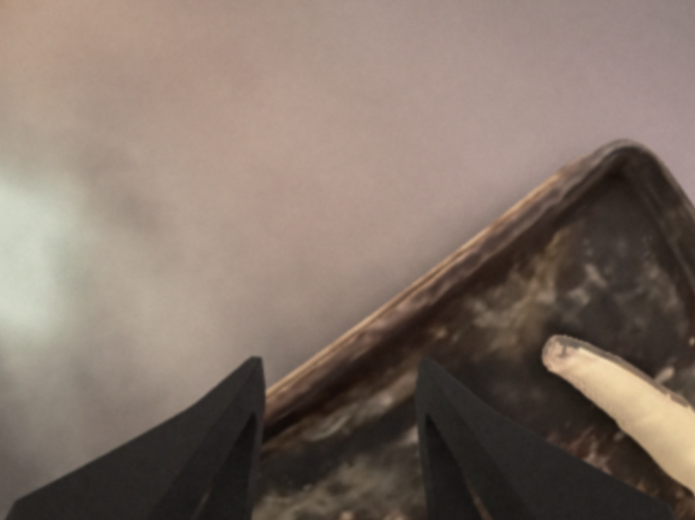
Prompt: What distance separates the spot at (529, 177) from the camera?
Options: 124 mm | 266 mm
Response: 266 mm

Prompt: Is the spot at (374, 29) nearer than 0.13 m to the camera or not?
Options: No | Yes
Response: No

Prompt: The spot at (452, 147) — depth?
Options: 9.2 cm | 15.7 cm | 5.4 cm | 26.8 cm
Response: 26.8 cm

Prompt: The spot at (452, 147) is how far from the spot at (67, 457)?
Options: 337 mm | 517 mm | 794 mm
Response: 337 mm

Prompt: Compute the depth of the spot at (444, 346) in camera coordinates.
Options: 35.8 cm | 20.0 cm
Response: 20.0 cm

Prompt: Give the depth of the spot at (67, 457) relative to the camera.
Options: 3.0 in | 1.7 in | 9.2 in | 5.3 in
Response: 9.2 in

